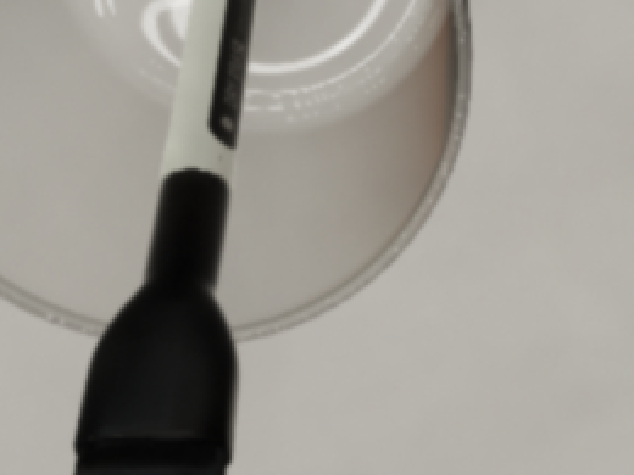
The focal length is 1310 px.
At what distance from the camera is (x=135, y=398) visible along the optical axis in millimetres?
166

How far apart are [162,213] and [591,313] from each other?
12.1 cm

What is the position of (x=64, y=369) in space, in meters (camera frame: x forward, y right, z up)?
(0.294, -0.055, -0.029)

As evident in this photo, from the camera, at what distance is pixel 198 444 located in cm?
16.2

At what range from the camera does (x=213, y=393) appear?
0.544 ft

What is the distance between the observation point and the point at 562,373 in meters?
0.281

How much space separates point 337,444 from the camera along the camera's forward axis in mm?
294

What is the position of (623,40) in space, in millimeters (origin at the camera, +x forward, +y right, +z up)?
(249, 59, 38)

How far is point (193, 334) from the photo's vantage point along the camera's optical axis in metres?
0.171

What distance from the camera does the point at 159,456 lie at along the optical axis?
0.161 m

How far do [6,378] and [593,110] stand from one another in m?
0.141

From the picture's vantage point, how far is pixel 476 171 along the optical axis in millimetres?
264

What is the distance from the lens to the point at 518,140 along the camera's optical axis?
0.260 meters

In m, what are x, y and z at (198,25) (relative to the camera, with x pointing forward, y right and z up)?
(0.207, -0.018, 0.033)

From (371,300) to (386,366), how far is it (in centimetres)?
1.6
